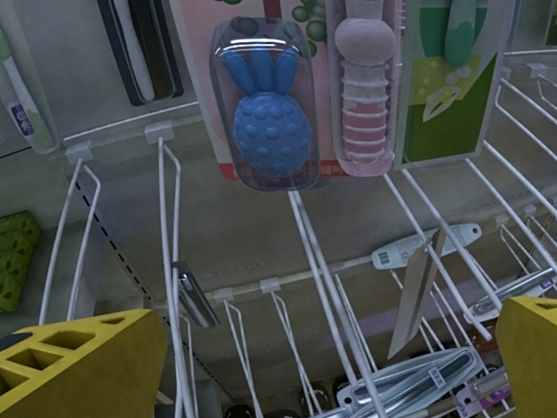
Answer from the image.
deeper of the hanging white green pack at (17, 85) and the green package at (461, 82)	the hanging white green pack
the clear blister pack at (415, 365) camera range	48.4 centimetres
range to the spot at pixel (522, 336)	7.4 centimetres
the hanging black pack at (139, 59) observed depth	29.7 centimetres
nearer of the spot at pixel (180, 122) and the spot at pixel (364, 249)	the spot at pixel (180, 122)
